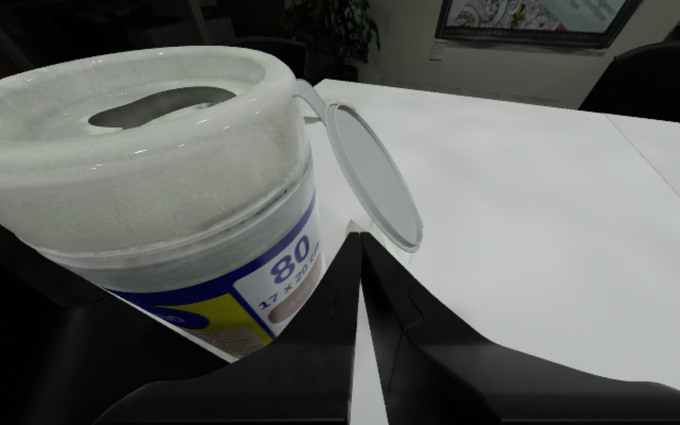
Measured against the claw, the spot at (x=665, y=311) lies right.
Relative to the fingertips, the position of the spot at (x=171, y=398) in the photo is lower.
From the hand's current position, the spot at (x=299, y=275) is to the left.
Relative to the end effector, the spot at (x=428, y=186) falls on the right.
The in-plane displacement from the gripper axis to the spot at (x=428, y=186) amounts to 0.14 metres right and 0.08 metres down.
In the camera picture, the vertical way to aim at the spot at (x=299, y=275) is down.
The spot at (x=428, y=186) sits 0.36 metres from the camera.
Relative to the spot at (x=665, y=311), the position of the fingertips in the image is higher.
